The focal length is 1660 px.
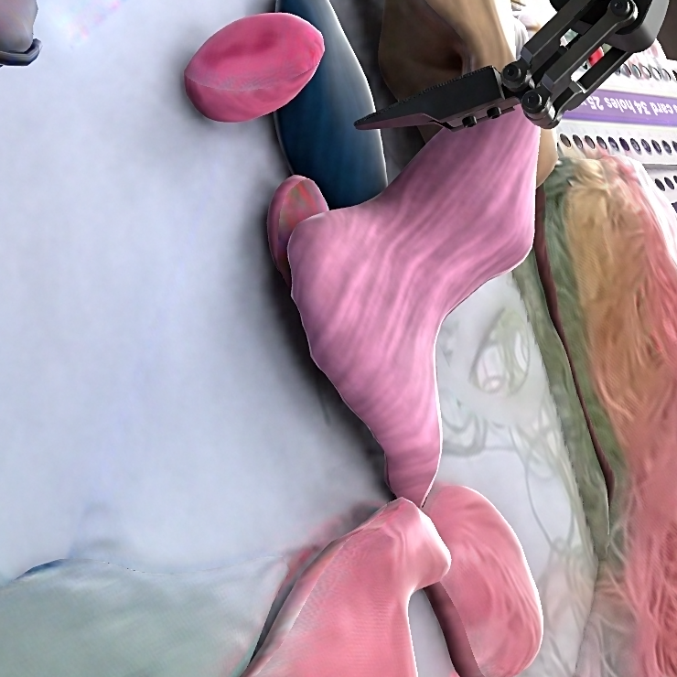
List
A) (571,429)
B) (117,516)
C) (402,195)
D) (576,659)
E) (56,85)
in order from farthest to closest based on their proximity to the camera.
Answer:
(571,429) → (576,659) → (402,195) → (56,85) → (117,516)

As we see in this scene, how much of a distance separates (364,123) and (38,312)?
0.16 meters

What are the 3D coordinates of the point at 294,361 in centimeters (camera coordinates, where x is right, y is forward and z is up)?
(-1.7, 65.4, -0.9)

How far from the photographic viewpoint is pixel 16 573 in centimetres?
50.1

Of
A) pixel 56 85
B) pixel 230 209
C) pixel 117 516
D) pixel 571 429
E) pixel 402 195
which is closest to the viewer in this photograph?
pixel 117 516

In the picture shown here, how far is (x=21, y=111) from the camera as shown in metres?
0.57

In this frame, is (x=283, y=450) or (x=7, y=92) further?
(x=283, y=450)

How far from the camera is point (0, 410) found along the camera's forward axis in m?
0.52

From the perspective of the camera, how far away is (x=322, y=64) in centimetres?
70.0

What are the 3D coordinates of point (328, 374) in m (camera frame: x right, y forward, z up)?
(-0.004, 0.638, -0.014)

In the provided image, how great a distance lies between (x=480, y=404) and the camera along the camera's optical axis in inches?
30.05

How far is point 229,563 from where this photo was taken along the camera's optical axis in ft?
1.91

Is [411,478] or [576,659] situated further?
[576,659]

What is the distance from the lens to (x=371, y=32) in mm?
798

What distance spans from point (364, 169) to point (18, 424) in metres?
0.23

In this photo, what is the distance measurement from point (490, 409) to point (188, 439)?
0.22m

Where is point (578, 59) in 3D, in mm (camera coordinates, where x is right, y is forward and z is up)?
(86, 591, 100)

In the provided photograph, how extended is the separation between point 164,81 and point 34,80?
74 millimetres

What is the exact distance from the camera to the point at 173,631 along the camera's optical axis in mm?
537

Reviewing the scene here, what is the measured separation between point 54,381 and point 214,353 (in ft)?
0.29

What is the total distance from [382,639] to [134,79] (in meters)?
0.23

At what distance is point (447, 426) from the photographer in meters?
0.73

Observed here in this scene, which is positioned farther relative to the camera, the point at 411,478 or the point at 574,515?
the point at 574,515
